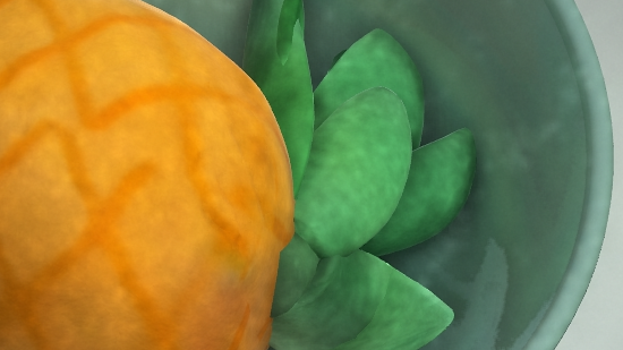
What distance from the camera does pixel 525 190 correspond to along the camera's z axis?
1.685 ft

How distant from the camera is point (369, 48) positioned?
0.547 m

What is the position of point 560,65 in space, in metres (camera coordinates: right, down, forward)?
(0.045, -0.020, 0.511)

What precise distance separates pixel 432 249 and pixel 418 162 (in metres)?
0.023

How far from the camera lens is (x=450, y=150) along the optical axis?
1.746 feet

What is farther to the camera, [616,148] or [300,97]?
[616,148]

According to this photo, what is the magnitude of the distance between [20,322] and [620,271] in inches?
6.00

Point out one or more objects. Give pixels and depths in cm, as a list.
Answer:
- orange pineapple plushie [197,241]: 48.1 cm

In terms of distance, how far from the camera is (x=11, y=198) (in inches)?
18.81

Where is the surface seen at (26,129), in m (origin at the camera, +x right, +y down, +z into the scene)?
(-0.049, -0.008, 0.480)

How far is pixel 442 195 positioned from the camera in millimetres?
530

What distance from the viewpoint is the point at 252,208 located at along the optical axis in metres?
0.490

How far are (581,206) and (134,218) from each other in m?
0.078

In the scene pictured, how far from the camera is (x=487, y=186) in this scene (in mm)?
530

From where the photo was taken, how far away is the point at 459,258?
1.757ft

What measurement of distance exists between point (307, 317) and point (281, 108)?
0.138 feet

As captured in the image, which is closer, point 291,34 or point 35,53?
point 35,53

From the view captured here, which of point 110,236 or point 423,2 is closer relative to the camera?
point 110,236
